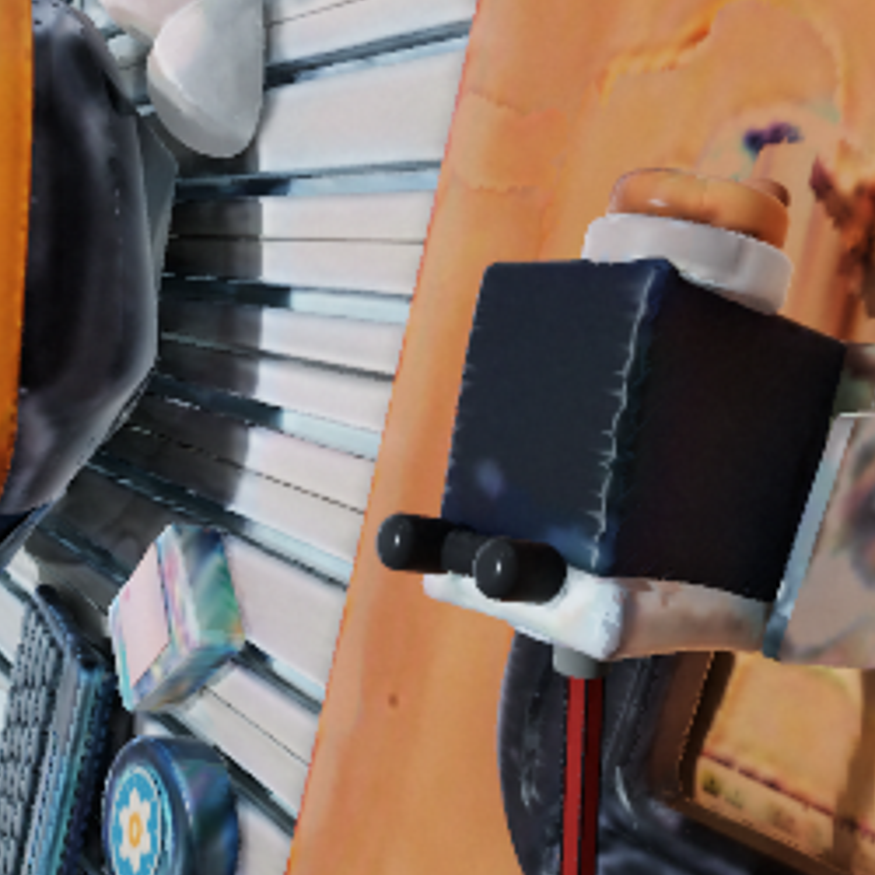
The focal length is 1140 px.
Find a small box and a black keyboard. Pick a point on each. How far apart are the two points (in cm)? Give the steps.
Small box: at (169, 659), depth: about 43.6 cm
Black keyboard: at (57, 712), depth: about 51.6 cm
Offset in the image plane: about 7.8 cm
Depth offset = 51.6 - 43.6 = 8.0 cm
Straight-line distance = sqrt(offset in the image plane^2 + depth offset^2) = sqrt(7.8^2 + 8.0^2) = 11.2 cm
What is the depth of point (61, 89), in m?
0.425
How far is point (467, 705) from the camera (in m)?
0.324
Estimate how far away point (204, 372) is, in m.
0.493
